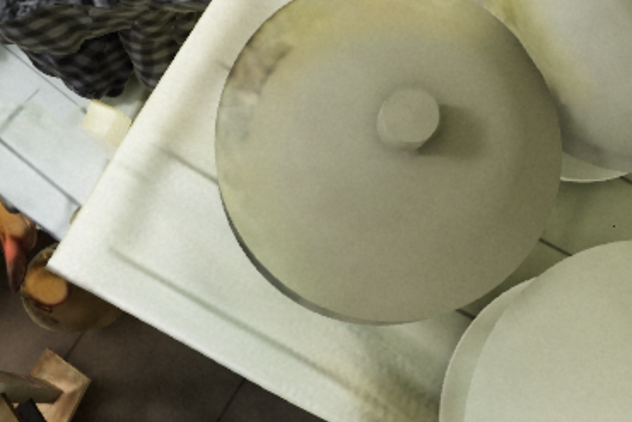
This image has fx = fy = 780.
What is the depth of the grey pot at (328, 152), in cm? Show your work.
Actual span: about 19.0 cm
Edge pixels: (220, 195), (553, 100)
Apparent span = sqrt((553 - 220)^2 + (195 - 100)^2) = 346 px
Distance from the camera = focal length * actual span / apparent span = 780 * 19.0 / 346 = 42.8 cm
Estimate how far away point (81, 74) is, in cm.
71.7
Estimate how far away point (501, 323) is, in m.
0.431
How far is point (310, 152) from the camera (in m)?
0.390
